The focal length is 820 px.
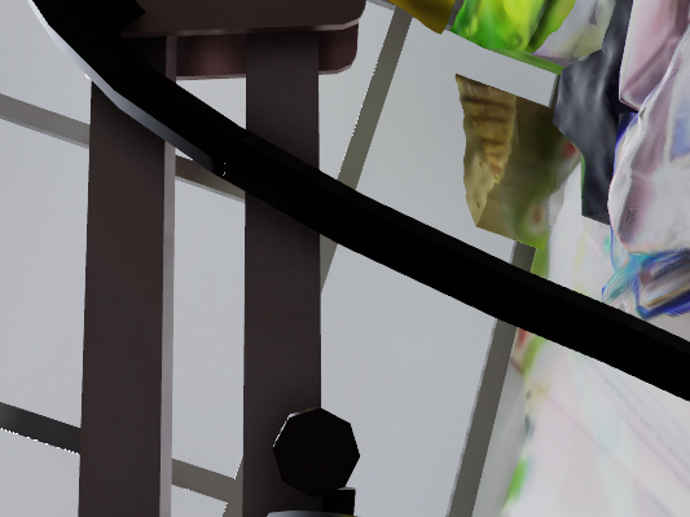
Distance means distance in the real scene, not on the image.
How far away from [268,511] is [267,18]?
2.29 inches

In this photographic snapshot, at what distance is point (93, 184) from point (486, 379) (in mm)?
1836

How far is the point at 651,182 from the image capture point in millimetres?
724

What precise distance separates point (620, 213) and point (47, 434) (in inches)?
52.78

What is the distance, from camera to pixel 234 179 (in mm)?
86

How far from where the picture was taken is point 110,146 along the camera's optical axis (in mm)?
99

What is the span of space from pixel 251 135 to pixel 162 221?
0.019m

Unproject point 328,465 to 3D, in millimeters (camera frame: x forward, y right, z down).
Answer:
(74, -2, 19)

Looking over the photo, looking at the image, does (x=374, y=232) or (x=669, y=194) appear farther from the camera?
(x=669, y=194)

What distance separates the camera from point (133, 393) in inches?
3.72

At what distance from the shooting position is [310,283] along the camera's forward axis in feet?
0.321

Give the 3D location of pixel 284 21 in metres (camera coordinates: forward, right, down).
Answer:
(0.100, -0.007, -0.029)

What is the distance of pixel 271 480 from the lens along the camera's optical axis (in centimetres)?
9.4

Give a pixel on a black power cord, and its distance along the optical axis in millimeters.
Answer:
[207,129], 85 millimeters

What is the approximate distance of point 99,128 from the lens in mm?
100

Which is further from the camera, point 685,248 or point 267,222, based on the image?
point 685,248

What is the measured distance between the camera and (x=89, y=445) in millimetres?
93
